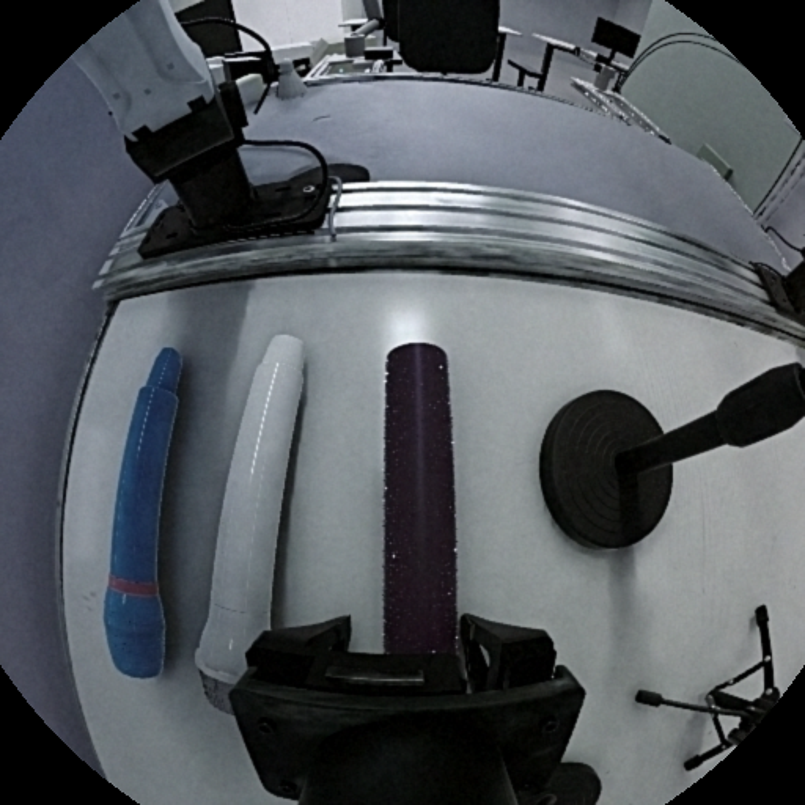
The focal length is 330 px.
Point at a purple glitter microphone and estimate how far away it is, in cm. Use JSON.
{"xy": [426, 554], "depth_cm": 14.1}
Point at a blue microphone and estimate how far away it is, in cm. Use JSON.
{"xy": [140, 604], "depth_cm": 13.0}
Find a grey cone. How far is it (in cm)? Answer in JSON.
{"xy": [291, 87], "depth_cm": 39.0}
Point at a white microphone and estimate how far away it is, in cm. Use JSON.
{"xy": [231, 606], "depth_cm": 13.0}
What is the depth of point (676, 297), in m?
0.27
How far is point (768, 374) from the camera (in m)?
0.07
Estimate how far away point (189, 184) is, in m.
0.18
